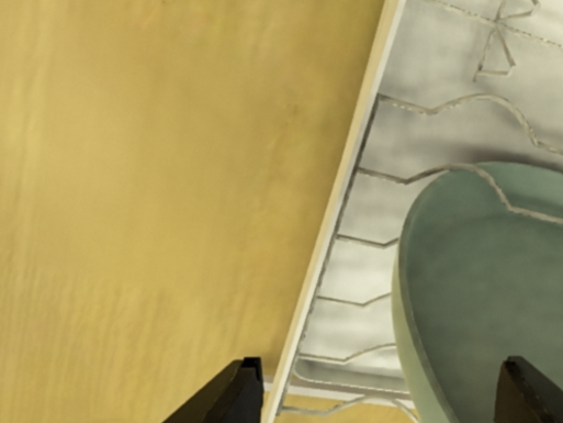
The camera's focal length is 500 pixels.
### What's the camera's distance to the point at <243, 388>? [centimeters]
~8.6 cm

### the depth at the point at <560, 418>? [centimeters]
~6.5 cm

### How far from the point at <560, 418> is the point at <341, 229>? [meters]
~0.215 m

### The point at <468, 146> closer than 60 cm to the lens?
yep

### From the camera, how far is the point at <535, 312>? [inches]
~8.1 in

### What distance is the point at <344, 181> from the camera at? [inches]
~8.0 in

